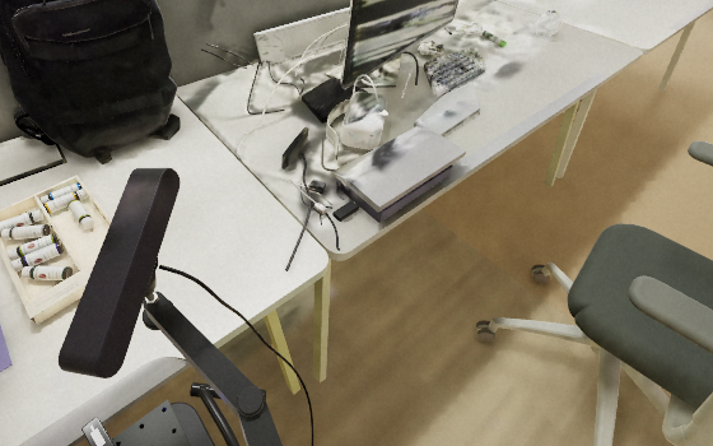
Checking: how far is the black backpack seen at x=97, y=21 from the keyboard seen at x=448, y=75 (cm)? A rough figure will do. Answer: 101
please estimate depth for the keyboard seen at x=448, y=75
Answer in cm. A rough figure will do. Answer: 127
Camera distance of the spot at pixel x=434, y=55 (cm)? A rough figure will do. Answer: 140
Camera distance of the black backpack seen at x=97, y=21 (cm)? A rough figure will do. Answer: 68
